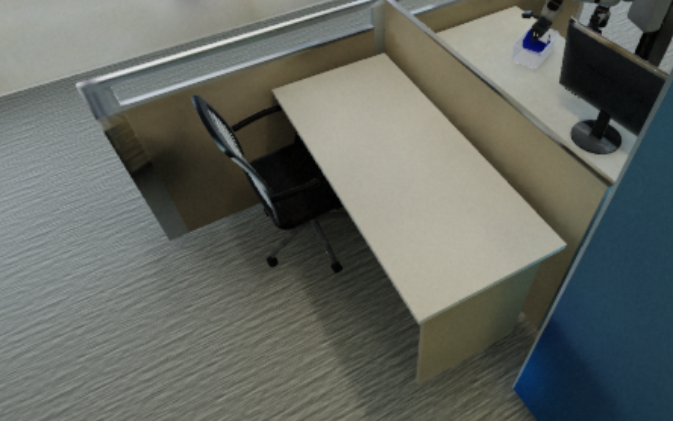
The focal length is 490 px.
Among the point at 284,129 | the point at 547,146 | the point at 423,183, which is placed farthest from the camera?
the point at 284,129

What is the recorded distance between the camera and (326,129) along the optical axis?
85.37 inches

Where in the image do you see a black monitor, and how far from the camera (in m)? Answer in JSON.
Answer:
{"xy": [605, 65], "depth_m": 1.744}

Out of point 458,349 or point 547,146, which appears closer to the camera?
point 547,146

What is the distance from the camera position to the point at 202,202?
106.87 inches

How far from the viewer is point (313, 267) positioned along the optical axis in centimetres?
260.9

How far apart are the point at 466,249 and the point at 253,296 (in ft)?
4.034

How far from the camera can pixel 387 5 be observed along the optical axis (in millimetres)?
2293

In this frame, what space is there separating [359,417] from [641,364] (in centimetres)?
121.0

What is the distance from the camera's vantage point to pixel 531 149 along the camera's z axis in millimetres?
1746

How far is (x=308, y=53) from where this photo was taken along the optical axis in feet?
7.673

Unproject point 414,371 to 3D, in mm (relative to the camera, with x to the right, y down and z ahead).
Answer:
(352, 721, 2212)

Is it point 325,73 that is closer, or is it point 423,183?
point 423,183

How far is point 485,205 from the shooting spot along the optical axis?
182.7 cm

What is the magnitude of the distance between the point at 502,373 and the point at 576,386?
1.862ft

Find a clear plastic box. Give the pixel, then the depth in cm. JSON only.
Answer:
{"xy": [531, 61], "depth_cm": 229.2}

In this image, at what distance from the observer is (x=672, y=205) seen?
0.960 meters

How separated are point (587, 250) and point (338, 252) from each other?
1533 millimetres

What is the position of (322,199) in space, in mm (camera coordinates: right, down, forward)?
(-63, -54, 2284)
